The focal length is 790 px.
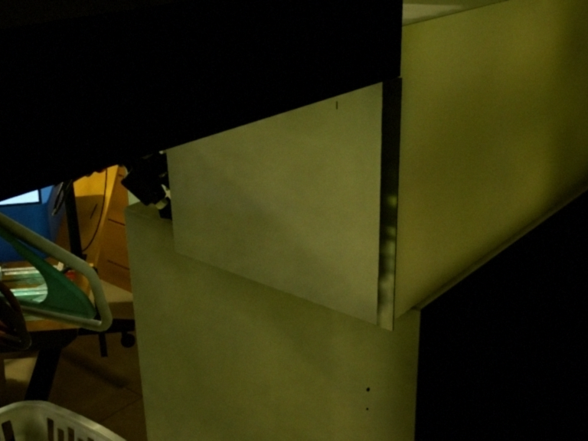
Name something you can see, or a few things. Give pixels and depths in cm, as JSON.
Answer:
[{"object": "white laundry basket", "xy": [27, 416], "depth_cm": 183.2}, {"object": "clothes hanger", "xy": [11, 319], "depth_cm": 59.1}]

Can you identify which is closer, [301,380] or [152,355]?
[301,380]

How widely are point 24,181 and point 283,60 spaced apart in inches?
11.20

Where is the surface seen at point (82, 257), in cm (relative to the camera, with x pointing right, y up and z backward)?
(-61.1, -10.7, -226.1)

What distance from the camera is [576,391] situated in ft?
5.745

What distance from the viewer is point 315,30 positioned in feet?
2.489

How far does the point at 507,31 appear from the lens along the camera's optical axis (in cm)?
112.5

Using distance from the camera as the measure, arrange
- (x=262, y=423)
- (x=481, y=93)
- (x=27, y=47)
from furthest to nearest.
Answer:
(x=262, y=423)
(x=481, y=93)
(x=27, y=47)

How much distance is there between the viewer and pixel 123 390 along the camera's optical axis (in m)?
2.999

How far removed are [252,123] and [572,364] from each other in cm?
98.9

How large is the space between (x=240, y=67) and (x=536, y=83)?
702 millimetres

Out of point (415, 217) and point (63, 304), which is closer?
point (63, 304)

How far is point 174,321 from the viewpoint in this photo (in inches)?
57.27

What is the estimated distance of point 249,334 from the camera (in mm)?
1326

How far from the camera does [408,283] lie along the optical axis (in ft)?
3.475

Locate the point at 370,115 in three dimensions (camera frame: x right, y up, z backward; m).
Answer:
(0.091, 0.125, -0.942)

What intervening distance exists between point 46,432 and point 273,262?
99.3 centimetres

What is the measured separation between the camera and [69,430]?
109.25 inches
